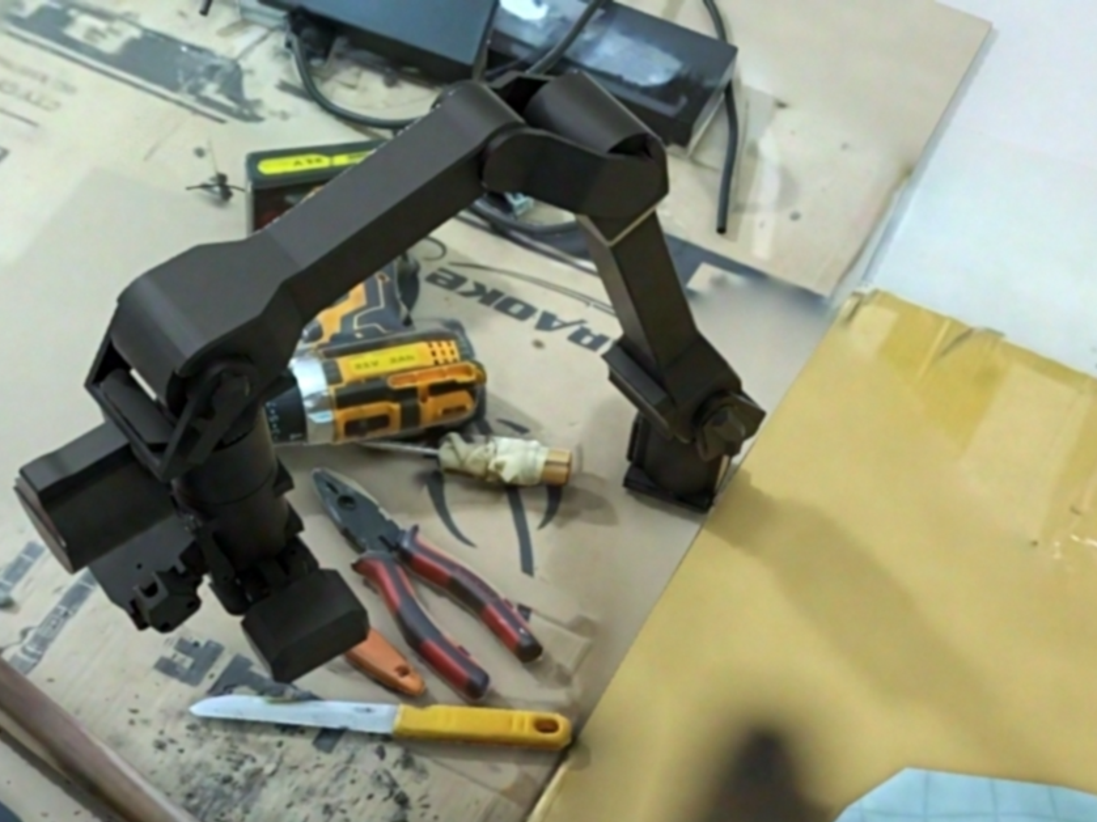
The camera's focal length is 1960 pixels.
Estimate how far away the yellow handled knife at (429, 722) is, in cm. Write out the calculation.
Real size ≈ 23.9 cm
Edges: (191, 707), (570, 732)
Size in the image = sqrt((570 - 191)^2 + (732 - 707)^2) = 380 px
Distance = focal length * real size / size in the image = 1960 * 23.9 / 380 = 123.3 cm
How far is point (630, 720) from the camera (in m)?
1.272
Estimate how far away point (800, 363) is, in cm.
149.0
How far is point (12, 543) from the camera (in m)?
1.297
